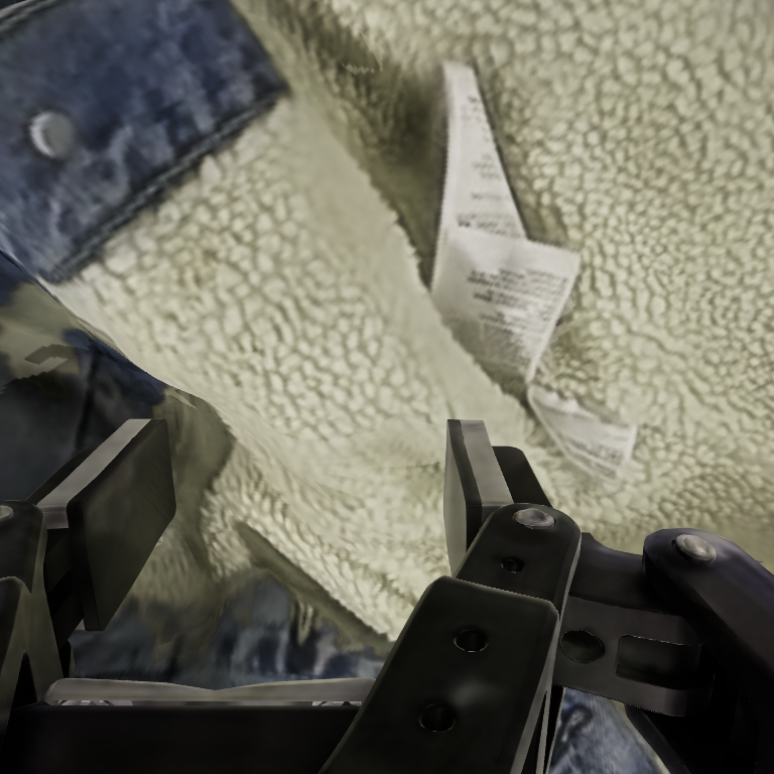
the surface at (237, 0) horizontal side vs hand: left
the surface at (484, 232) horizontal side vs hand: right
the surface at (725, 284) horizontal side vs hand: right
wrist-cam vertical offset from the gripper axis to the surface at (484, 232): up 4.0 centimetres
remaining fingertip advance to the surface at (725, 284): 7.5 centimetres
